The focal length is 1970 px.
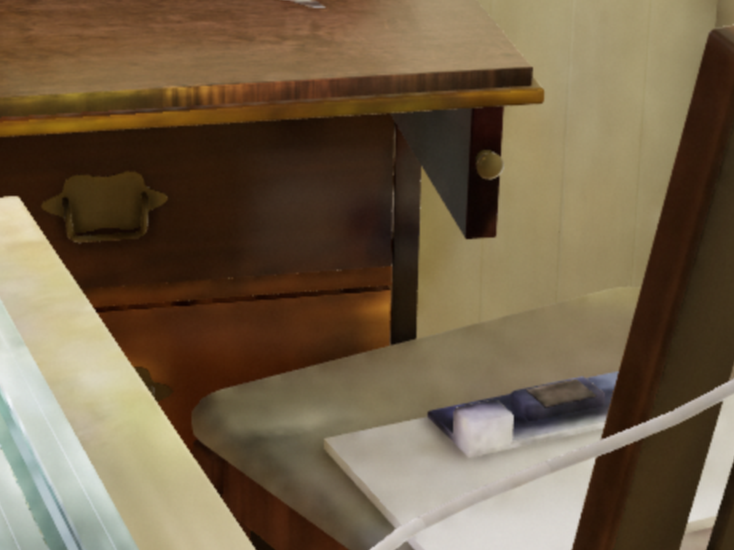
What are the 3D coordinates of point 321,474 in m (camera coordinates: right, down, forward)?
(-0.030, 0.131, 1.299)

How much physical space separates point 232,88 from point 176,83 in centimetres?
3.0

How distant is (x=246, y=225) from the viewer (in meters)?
1.429

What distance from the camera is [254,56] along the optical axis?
107.6cm

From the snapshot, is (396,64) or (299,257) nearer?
(396,64)

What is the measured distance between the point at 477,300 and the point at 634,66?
11.59 inches

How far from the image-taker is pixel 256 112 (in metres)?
1.041

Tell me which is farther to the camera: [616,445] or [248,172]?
[248,172]

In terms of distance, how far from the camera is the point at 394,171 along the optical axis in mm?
1443

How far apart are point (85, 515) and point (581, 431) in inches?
32.56

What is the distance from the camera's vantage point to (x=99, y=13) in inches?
44.75

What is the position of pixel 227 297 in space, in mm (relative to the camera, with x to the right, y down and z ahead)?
(-103, 16, 1454)

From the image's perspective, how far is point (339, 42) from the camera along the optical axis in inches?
43.30

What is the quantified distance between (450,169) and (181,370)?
359mm

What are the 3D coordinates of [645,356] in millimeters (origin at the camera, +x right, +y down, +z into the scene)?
(135, 39, 962)

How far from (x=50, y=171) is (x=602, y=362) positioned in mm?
424

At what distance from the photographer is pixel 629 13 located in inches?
78.83

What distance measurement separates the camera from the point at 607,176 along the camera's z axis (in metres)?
2.071

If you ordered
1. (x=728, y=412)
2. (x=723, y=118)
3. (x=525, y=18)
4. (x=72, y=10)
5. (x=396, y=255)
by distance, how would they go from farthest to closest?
(x=525, y=18) > (x=396, y=255) > (x=728, y=412) > (x=72, y=10) > (x=723, y=118)

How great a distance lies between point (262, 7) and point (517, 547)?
0.360 metres

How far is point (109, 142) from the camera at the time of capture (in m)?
1.381

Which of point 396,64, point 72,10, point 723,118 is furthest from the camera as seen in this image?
point 72,10

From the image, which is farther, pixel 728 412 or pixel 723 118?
pixel 728 412
